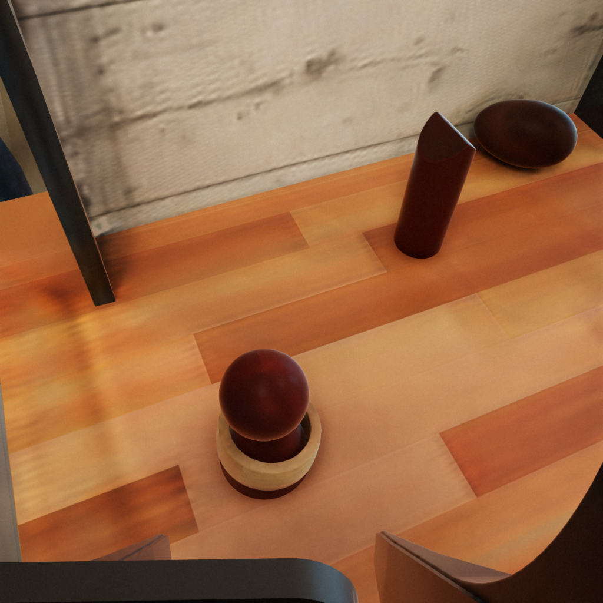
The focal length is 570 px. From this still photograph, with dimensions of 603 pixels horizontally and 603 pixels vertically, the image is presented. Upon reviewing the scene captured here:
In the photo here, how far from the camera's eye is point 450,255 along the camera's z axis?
31.3 cm

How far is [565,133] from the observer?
328 millimetres

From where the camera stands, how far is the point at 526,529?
0.228 m

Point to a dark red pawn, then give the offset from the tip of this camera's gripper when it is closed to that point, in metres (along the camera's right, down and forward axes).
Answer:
[252,381], offset (-0.008, -0.040, 0.029)

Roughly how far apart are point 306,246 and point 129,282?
95 mm

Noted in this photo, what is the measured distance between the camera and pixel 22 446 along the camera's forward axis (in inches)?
9.43

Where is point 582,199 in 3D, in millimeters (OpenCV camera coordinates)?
(169, -61, 343)

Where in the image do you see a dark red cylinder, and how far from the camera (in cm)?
(434, 179), 26.5 cm

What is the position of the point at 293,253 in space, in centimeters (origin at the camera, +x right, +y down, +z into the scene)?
(-0.4, -2.6, 30.9)

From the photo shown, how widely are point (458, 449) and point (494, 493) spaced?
0.022 metres

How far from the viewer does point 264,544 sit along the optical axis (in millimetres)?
221

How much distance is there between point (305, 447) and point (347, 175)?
0.187m

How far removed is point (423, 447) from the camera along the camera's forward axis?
0.247 m

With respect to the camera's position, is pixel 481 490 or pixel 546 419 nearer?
pixel 481 490

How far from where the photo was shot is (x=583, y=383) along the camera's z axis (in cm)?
26.9

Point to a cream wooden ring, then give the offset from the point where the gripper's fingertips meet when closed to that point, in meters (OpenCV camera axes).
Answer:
(245, 474), offset (-0.013, -0.001, 0.059)

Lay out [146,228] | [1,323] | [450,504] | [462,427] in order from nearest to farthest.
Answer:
1. [450,504]
2. [462,427]
3. [1,323]
4. [146,228]

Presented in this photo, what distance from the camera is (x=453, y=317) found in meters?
0.288

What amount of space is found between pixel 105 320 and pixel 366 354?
128mm

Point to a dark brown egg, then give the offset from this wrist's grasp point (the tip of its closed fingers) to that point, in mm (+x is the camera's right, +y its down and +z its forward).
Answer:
[529,129], offset (138, -164, 175)

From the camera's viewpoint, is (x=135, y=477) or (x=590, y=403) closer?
(x=135, y=477)
